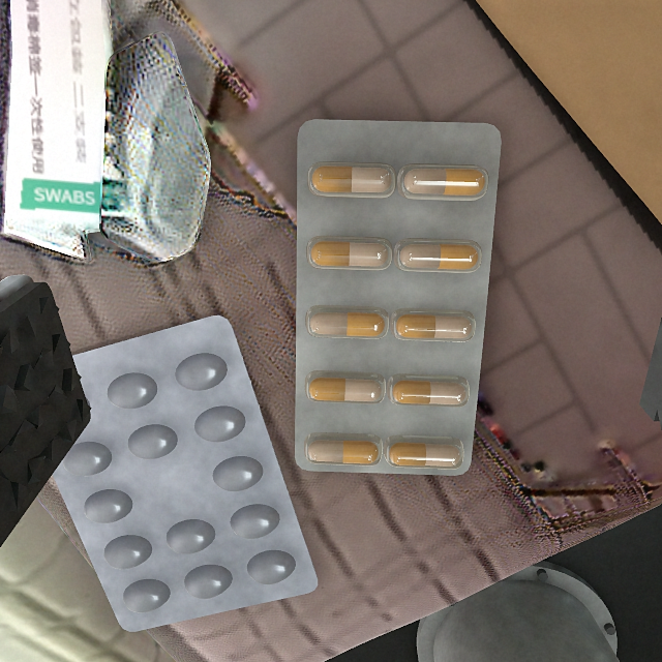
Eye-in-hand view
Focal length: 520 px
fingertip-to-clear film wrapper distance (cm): 10.3
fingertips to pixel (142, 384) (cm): 10.6
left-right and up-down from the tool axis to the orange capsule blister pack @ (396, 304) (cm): 1.3 right / 2.8 down
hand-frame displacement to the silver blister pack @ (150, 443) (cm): 6.1 left / 7.0 down / 6.2 forward
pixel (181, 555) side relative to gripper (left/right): left
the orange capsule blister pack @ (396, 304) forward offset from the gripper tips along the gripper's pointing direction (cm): 7.5
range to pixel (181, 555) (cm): 17.4
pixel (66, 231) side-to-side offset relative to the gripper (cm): 8.2 left
